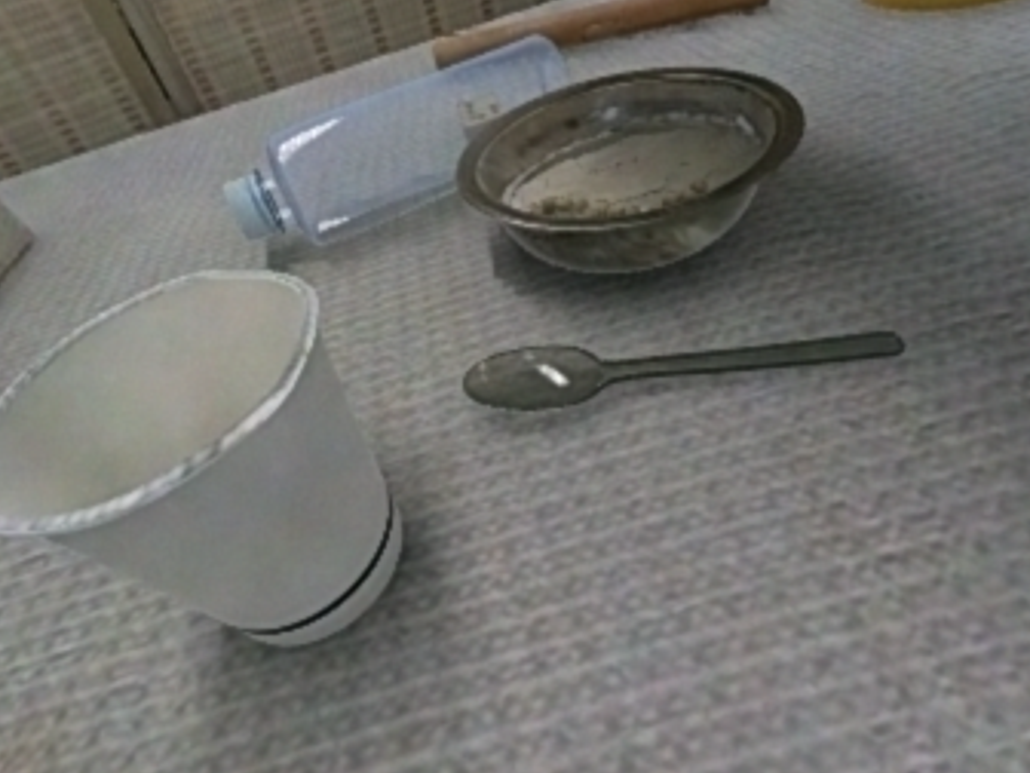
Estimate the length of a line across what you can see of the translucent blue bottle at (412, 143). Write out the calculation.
Actual size ≈ 16.2 cm
Opposite edges: (263, 203), (573, 80)
Size in pixels = √((573 - 263)² + (203 - 80)²) = 334 px
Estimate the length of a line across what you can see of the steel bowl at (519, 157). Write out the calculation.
Actual size ≈ 11.9 cm
Opposite edges: (478, 209), (805, 127)
Size in pixels = √((805 - 478)² + (209 - 127)²) = 337 px
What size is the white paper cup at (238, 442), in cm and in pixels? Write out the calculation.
Actual size ≈ 9.2 cm
Opposite edges: (34, 362), (395, 504)
Size in pixels = √((395 - 34)² + (504 - 362)²) = 388 px
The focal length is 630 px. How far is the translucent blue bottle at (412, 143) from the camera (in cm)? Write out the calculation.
Depth = focal length × actual size / size in pixels = 630 × 16.2 / 334 = 30.6 cm
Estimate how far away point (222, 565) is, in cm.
12.7
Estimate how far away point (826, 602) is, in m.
0.140
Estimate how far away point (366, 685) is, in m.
0.151
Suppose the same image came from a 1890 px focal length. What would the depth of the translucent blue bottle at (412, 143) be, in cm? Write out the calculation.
Depth = focal length × actual size / size in pixels = 1890 × 16.2 / 334 = 91.7 cm
